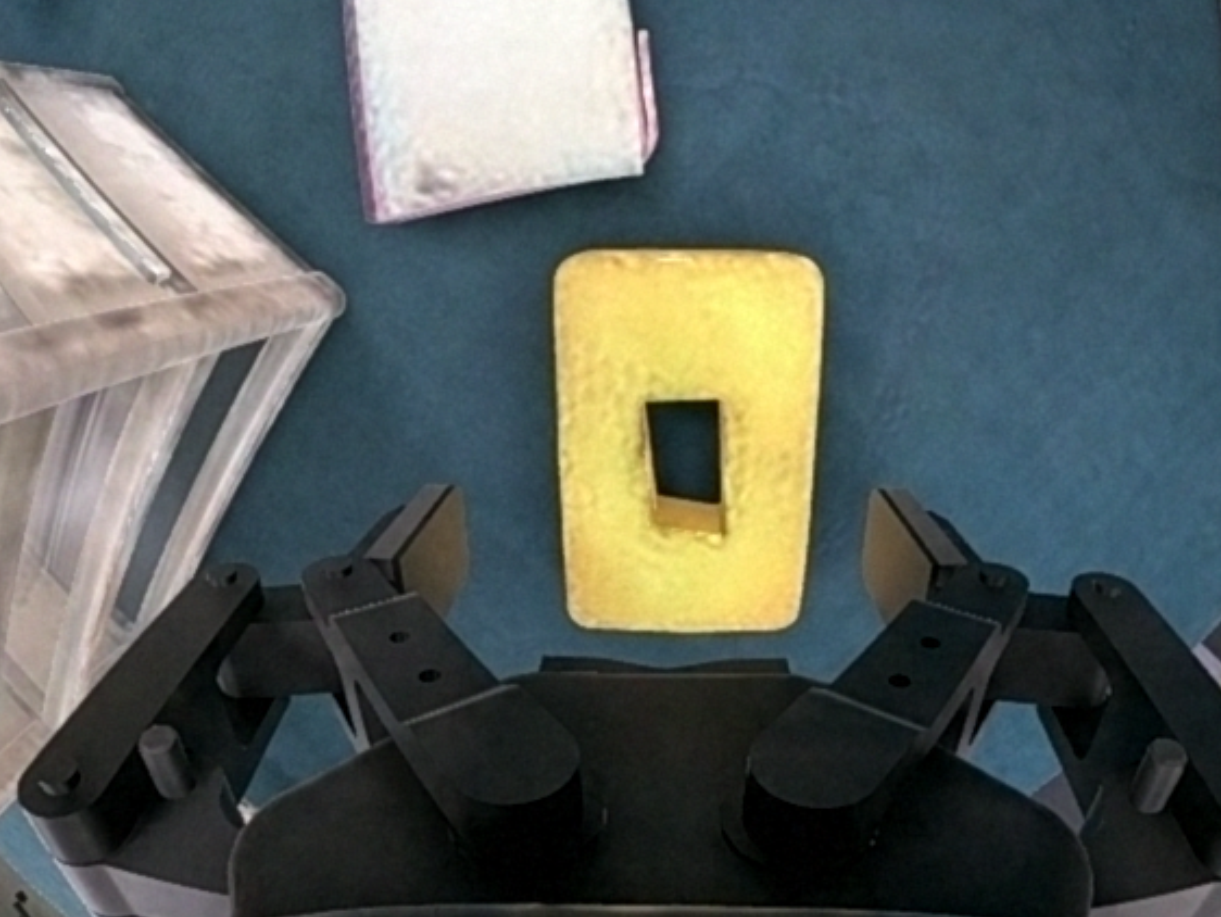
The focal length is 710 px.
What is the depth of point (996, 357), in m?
0.204
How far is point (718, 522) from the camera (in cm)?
20.5
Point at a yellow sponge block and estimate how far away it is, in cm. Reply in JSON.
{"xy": [615, 542], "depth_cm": 19.8}
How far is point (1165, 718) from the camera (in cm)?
6.0
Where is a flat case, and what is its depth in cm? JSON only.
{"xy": [470, 111], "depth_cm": 17.3}
